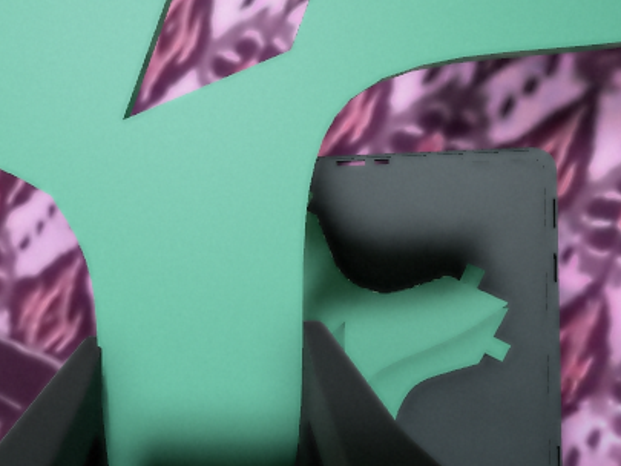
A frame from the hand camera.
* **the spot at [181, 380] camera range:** 0.116 m
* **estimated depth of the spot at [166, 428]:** 0.116 m
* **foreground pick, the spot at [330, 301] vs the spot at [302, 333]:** the spot at [302, 333]
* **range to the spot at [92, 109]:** 0.113 m
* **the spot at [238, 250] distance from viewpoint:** 0.116 m
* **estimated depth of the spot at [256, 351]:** 0.117 m
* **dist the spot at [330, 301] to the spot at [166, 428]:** 0.276 m
